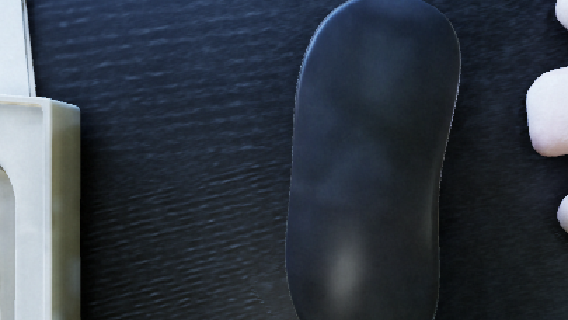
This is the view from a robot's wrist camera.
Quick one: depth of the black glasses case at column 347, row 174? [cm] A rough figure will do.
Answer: 16 centimetres
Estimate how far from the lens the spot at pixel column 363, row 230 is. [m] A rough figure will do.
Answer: 0.15 metres
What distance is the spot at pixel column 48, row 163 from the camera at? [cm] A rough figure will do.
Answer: 22 centimetres
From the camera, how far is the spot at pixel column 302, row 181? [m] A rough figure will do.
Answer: 0.16 metres
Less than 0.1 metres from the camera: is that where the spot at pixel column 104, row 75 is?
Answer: No
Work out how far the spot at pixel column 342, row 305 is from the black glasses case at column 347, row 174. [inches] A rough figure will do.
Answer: 2 inches
